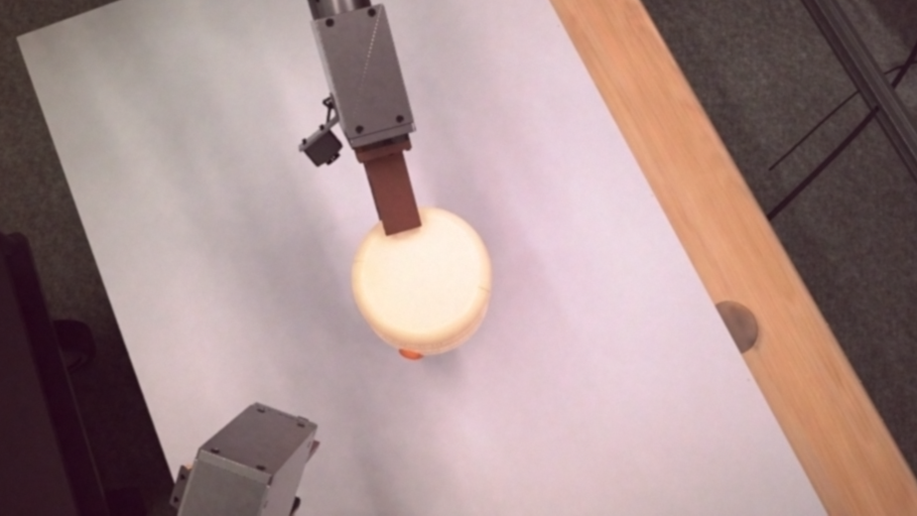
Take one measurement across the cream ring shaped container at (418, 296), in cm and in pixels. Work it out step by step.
Physical size ≈ 10.0 cm
Opposite edges: (358, 306), (489, 258)
Size in pixels = √((489 − 358)² + (306 − 258)²) = 140 px
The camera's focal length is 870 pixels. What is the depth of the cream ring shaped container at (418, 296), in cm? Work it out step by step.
Depth = focal length × physical size ÷ size in pixels = 870 × 10.0 ÷ 140 = 62.1 cm
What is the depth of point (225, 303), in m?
0.777
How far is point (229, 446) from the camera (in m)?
0.481
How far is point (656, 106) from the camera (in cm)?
88.8
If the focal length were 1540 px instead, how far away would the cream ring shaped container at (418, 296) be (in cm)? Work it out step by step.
Depth = focal length × physical size ÷ size in pixels = 1540 × 10.0 ÷ 140 = 110.0 cm
